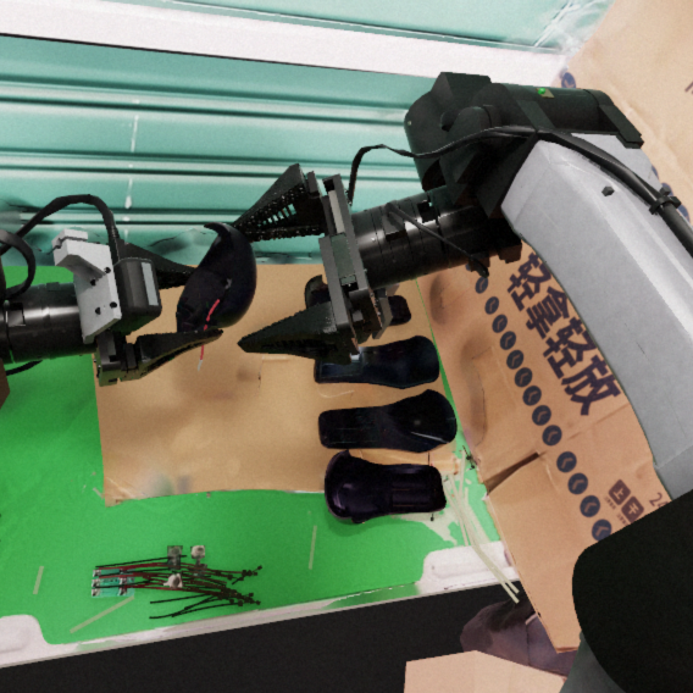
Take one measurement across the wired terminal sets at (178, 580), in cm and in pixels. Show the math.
Physical size ≈ 14.7 cm
Opposite edges: (91, 589), (257, 572)
Apparent size = √((257 - 91)² + (589 - 572)²) = 167 px
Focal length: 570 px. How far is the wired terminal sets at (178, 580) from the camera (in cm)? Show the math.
Distance from the camera = focal length · physical size / apparent size = 570 · 14.7 / 167 = 50.2 cm
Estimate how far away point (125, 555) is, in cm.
52.7
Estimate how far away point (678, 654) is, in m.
0.212
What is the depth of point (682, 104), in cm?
43.7
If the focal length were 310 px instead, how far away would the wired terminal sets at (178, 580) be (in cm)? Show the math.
Distance from the camera = focal length · physical size / apparent size = 310 · 14.7 / 167 = 27.3 cm
